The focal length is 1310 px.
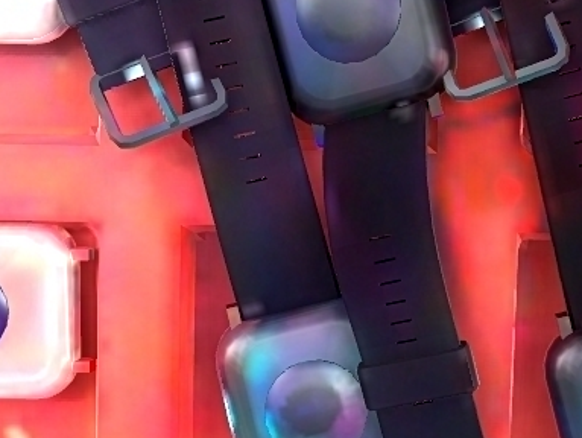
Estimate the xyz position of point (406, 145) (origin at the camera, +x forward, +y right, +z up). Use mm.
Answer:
(260, 23, 15)

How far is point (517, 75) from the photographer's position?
25.6 cm

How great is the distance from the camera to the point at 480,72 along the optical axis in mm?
270

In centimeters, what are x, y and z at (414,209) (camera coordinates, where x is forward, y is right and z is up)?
(25.7, 2.4, 0.2)

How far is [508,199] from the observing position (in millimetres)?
272

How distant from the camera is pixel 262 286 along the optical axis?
0.273 meters

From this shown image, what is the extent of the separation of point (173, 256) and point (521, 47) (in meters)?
0.084

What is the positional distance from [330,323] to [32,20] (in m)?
0.089

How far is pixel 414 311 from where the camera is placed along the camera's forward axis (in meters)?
0.263

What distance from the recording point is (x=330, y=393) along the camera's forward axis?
0.271 meters

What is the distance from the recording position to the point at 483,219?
0.894 feet

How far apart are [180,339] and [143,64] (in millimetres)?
59

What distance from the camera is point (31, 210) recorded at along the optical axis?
277mm

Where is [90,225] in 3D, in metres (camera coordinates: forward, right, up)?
(0.280, -0.043, -0.001)

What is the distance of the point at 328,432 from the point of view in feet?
0.891

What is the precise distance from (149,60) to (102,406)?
0.074 metres
